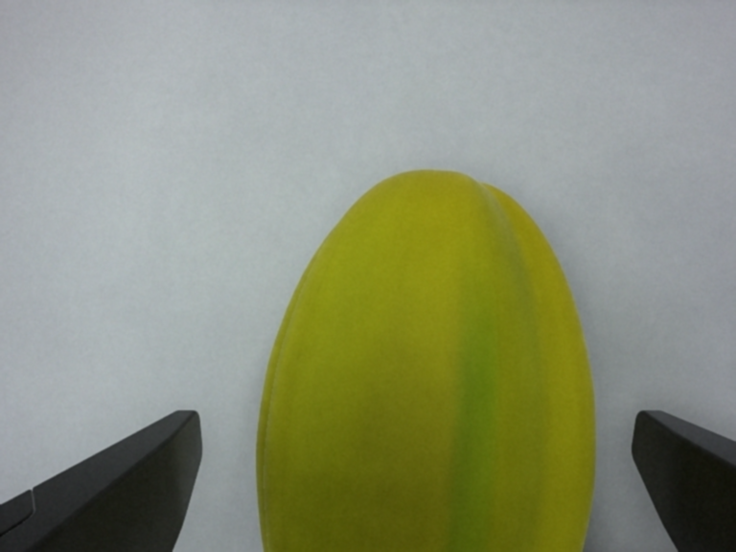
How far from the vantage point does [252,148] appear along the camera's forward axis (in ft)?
0.600

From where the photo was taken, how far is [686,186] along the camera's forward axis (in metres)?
0.138

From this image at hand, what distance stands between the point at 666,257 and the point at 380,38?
106 mm

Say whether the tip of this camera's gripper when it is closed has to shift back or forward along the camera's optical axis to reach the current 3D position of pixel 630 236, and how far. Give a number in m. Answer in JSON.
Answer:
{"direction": "forward", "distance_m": 0.029}

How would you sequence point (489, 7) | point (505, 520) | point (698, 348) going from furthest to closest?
1. point (489, 7)
2. point (698, 348)
3. point (505, 520)

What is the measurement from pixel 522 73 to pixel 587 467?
0.361 ft

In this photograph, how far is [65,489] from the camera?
7.6 cm

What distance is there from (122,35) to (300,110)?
0.289ft

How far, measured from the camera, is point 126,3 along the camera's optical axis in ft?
0.709

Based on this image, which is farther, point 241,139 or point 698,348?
point 241,139

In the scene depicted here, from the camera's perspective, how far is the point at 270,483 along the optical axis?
89 millimetres

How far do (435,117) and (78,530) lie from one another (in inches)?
5.30

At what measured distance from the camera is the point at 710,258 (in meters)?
0.133

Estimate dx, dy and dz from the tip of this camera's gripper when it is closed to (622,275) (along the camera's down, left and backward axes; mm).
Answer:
(-32, -53, -28)

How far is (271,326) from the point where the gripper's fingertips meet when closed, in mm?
70

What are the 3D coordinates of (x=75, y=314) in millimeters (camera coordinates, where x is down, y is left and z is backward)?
(13, 100, -192)

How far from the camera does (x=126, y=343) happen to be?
18.3 centimetres

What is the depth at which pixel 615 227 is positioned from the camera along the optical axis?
14.2 centimetres

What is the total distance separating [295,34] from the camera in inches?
7.36

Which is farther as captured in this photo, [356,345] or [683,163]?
[683,163]

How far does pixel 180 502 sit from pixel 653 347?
0.109 meters

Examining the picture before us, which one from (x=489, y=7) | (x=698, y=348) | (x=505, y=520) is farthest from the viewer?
(x=489, y=7)

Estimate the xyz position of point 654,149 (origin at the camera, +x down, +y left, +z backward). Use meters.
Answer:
(-0.032, -0.073, -0.143)

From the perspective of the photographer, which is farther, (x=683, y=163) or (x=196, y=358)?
(x=196, y=358)

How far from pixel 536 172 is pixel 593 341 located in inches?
1.85

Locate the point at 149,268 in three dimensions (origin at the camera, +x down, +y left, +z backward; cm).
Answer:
(-0.2, 7.2, -18.6)

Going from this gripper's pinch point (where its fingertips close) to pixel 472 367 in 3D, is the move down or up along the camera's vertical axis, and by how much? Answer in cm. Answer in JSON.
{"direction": "up", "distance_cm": 1.8}
